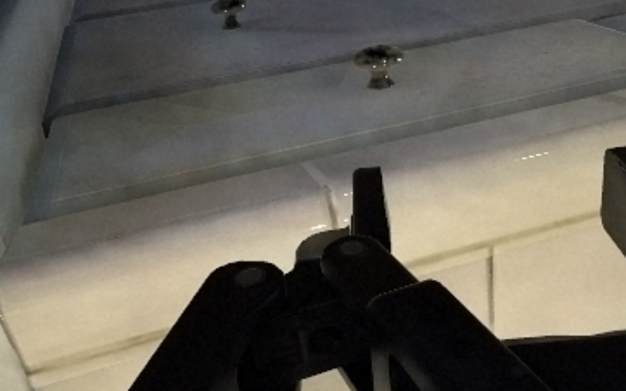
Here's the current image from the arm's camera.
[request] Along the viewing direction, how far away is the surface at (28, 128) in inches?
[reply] 15.7 inches
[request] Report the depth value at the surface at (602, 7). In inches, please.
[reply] 20.0 inches
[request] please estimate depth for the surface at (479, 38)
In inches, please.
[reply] 18.3 inches
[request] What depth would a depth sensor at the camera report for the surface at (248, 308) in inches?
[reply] 4.4 inches
